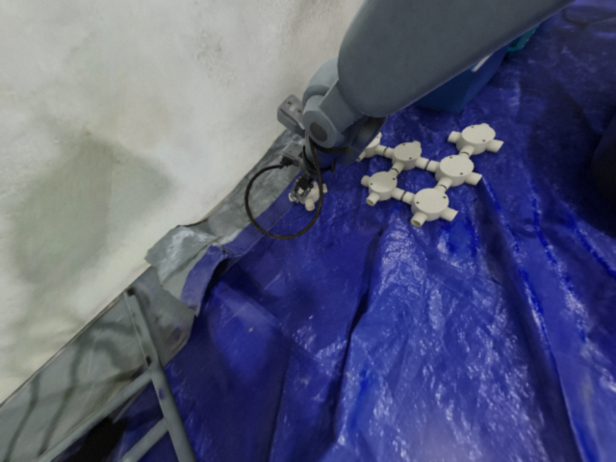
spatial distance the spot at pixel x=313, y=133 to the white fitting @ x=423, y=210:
302 mm
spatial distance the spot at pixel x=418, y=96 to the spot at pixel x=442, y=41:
33 mm
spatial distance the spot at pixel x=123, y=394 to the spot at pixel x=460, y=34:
735 mm
